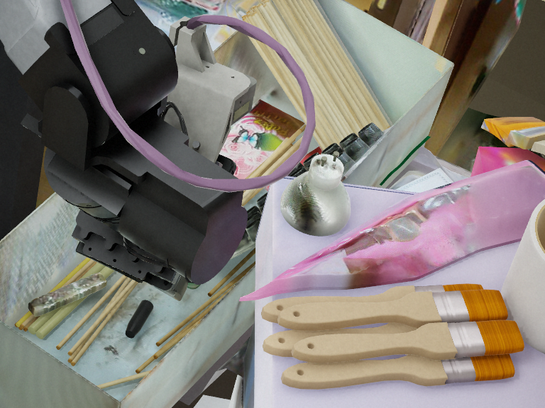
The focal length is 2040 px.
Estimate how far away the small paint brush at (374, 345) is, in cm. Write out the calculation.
Real size ≈ 15.3 cm
Edges: (291, 351), (521, 335)
Size in pixels = √((521 − 291)² + (351 − 335)²) = 231 px
Depth = focal length × real size ÷ size in pixels = 2040 × 15.3 ÷ 231 = 135.1 cm
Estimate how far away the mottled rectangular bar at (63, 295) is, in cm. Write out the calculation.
Real size ≈ 6.3 cm
Edges: (29, 310), (105, 278)
Size in pixels = √((105 − 29)² + (310 − 278)²) = 82 px
Depth = focal length × real size ÷ size in pixels = 2040 × 6.3 ÷ 82 = 156.7 cm
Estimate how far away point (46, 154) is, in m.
1.286
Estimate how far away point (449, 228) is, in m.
1.360
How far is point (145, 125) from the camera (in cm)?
127.0
